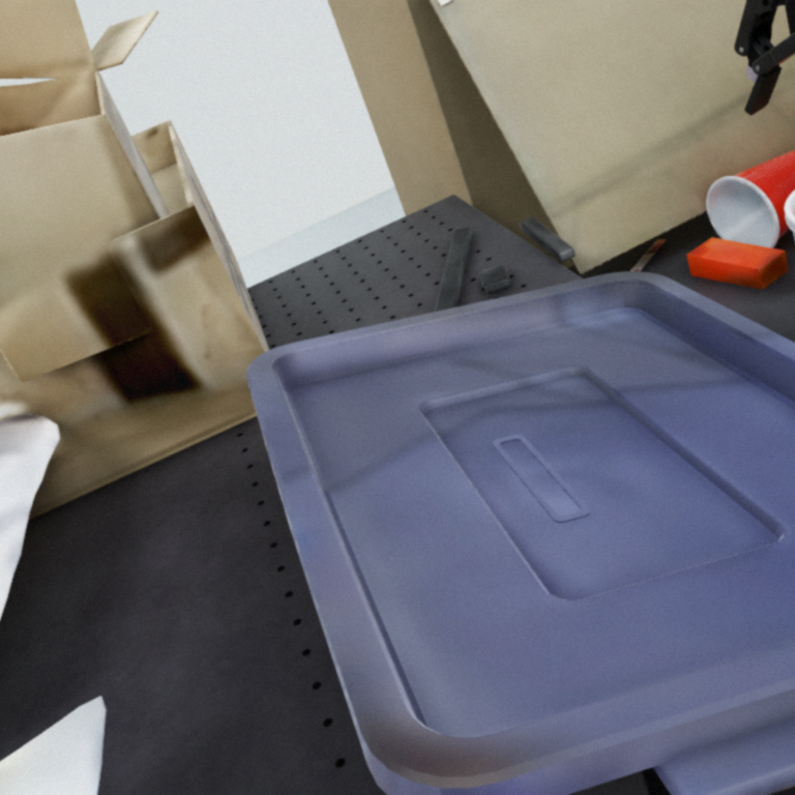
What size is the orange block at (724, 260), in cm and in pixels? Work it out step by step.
True span ≈ 8.2 cm
Edge pixels: (687, 254), (785, 272)
Apparent span = sqrt((785 - 687)^2 + (272 - 254)^2) = 100 px
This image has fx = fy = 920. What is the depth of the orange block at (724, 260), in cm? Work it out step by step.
Distance from the camera = focal length * true span / apparent span = 920 * 8.2 / 100 = 75.4 cm
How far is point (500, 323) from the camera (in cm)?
56.9
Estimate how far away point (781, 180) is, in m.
0.77
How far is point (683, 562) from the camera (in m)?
0.36
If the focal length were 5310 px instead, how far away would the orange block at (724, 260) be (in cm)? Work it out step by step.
Distance from the camera = focal length * true span / apparent span = 5310 * 8.2 / 100 = 435.4 cm
